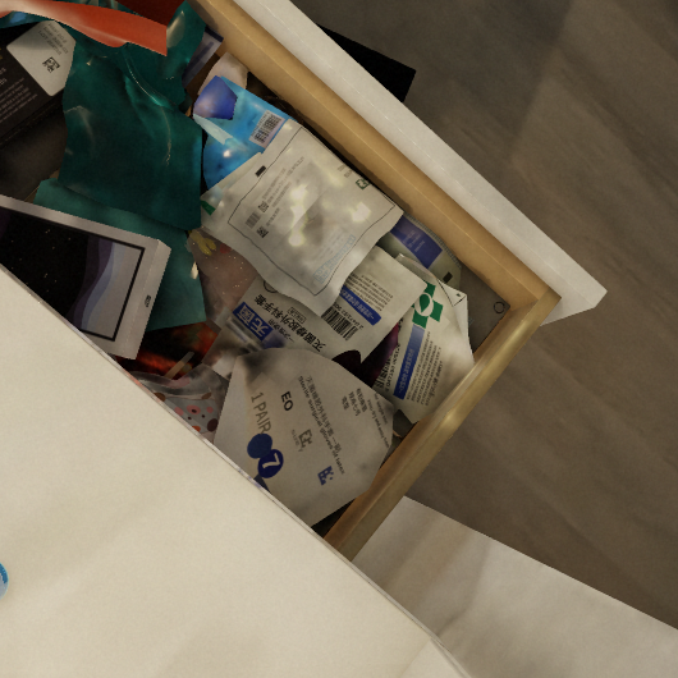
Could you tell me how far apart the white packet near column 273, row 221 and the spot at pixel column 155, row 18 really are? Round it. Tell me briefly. Best guess: 35 cm.
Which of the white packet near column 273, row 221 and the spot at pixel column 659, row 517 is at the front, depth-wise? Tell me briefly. Should be the white packet near column 273, row 221.
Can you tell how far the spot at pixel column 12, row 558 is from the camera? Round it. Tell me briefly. Somewhere near 46 cm.
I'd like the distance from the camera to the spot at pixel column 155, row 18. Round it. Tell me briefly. 30 cm.
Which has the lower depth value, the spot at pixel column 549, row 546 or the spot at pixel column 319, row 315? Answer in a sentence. Pretty sure it's the spot at pixel column 319, row 315.
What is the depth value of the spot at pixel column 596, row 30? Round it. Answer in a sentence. The camera is 157 cm from the spot at pixel column 596, row 30.
